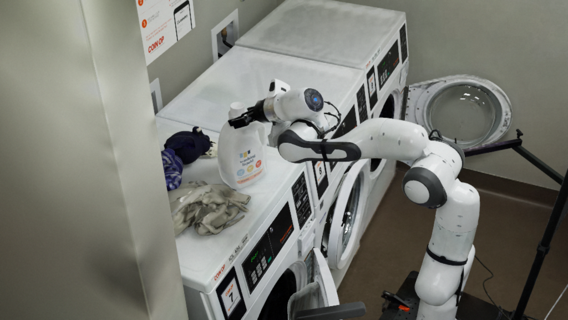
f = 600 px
Distance from pixel x=462, y=49 to the beige cloth at x=183, y=211 in cm?
approximately 212 cm
Estimate the camera's range to pixel x=247, y=15. I need it in cm.
approximately 331 cm
Guess how far pixel x=455, y=314 is from the lens. I need it in cm.
approximately 181 cm
At what distance from the camera does pixel x=359, y=168 appear in cm?
approximately 267 cm
Guess how far the beige cloth at x=183, y=211 is from the lens. I need it in cm.
approximately 183 cm
Estimate the distance from the camera to pixel x=462, y=49. I need it in cm.
approximately 332 cm
